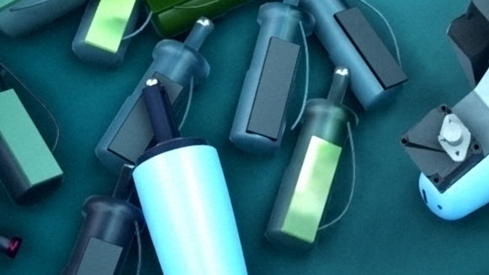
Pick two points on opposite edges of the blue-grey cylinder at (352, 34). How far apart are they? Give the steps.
Real span ≈ 3.5 cm
Opposite edges: (327, 52), (381, 15)
Apparent span = √((381 − 327)² + (52 − 15)²) = 65 px
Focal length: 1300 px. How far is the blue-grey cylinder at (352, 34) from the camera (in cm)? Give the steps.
Distance = focal length × real span ÷ apparent span = 1300 × 3.5 ÷ 65 = 70.0 cm
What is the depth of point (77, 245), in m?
0.588
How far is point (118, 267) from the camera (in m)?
0.588
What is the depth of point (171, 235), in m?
0.582
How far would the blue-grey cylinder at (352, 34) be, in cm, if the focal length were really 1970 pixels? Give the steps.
Distance = focal length × real span ÷ apparent span = 1970 × 3.5 ÷ 65 = 106.1 cm
